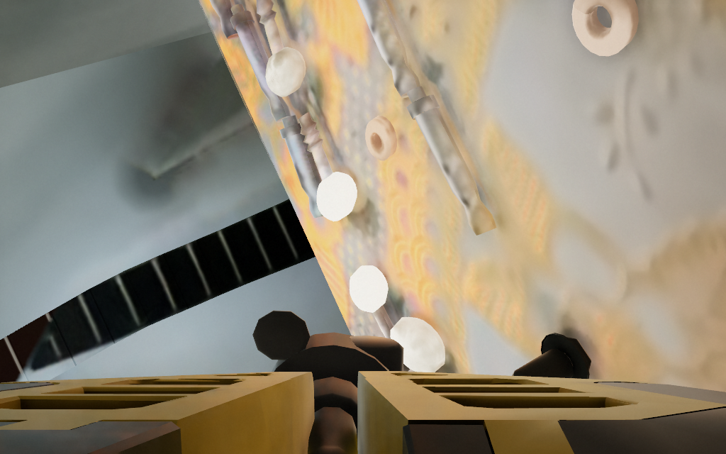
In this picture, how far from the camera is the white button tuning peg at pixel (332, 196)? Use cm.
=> 23.6
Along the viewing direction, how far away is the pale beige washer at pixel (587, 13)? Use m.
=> 0.139
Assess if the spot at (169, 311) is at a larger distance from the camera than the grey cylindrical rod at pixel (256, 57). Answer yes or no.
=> yes
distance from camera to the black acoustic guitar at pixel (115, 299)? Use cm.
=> 61.5
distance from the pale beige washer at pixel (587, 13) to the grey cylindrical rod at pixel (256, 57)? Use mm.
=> 137
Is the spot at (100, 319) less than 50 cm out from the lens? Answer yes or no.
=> no
